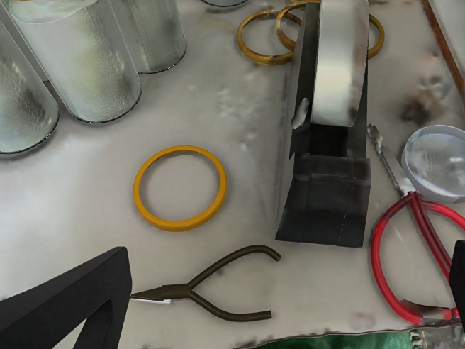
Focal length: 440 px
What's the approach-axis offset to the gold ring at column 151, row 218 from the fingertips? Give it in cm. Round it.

19 centimetres more.

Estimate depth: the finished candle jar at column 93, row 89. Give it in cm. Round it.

Roughly 36 centimetres.

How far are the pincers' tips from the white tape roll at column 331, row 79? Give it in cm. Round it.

Approximately 17 centimetres.

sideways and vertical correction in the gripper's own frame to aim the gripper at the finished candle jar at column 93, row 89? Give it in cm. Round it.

The sideways and vertical offset from the gripper's axis to the finished candle jar at column 93, row 89 is 15 centimetres left and 2 centimetres down.

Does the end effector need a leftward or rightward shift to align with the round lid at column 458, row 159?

Going by the photo, right.

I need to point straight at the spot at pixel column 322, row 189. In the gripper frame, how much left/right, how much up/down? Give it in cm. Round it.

In the gripper's frame, pointing the fingers straight at the spot at pixel column 322, row 189 calls for a shift of 3 centimetres right and 5 centimetres down.

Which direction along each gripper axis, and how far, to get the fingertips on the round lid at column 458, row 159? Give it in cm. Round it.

Using the gripper's own axes, the move from the fingertips to the round lid at column 458, row 159 is 15 centimetres right, 8 centimetres down and 24 centimetres forward.

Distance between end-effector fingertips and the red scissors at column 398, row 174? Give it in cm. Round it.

Something like 26 centimetres.

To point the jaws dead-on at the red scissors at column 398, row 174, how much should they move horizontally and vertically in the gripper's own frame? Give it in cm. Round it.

In the end effector's frame, pointing the fingers straight at the red scissors at column 398, row 174 calls for a shift of 10 centimetres right and 8 centimetres down.

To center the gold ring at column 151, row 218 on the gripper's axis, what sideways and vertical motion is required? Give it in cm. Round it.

Move the gripper 10 centimetres left and 10 centimetres down.

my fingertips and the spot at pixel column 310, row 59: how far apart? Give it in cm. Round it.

approx 24 centimetres

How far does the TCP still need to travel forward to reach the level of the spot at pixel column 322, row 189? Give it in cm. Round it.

I'd say 14 centimetres.

